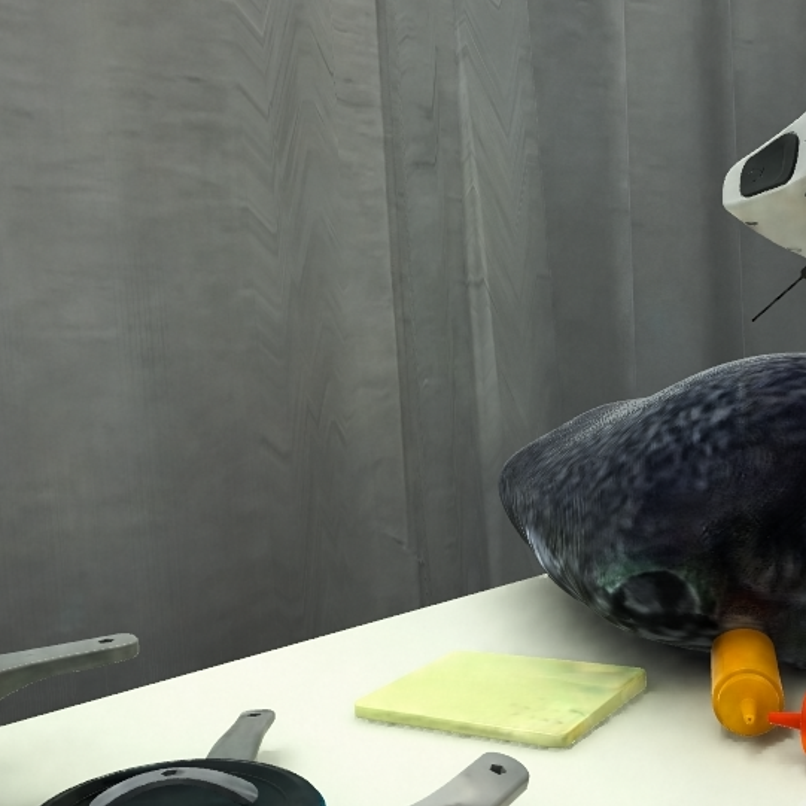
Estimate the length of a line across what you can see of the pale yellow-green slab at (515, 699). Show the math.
Physical span ≈ 13.9 cm
Opposite edges: (384, 686), (616, 709)
Apparent span = sqrt((616 - 384)^2 + (709 - 686)^2) = 233 px
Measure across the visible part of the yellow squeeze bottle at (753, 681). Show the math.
Physical span ≈ 3.4 cm
Opposite edges: (712, 683), (780, 681)
Apparent span = sqrt((780 - 712)^2 + (683 - 681)^2) = 68 px
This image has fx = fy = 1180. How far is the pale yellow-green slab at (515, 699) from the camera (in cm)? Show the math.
Distance from the camera = focal length * physical span / apparent span = 1180 * 13.9 / 233 = 70.4 cm
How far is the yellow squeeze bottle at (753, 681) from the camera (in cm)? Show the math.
Distance from the camera = focal length * physical span / apparent span = 1180 * 3.4 / 68 = 59.0 cm
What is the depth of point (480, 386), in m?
1.346
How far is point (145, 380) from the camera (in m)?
1.012
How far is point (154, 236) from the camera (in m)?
1.017
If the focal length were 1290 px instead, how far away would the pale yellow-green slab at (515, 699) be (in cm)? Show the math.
Distance from the camera = focal length * physical span / apparent span = 1290 * 13.9 / 233 = 77.0 cm
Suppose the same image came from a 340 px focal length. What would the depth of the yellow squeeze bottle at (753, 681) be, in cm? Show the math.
Distance from the camera = focal length * physical span / apparent span = 340 * 3.4 / 68 = 17.0 cm
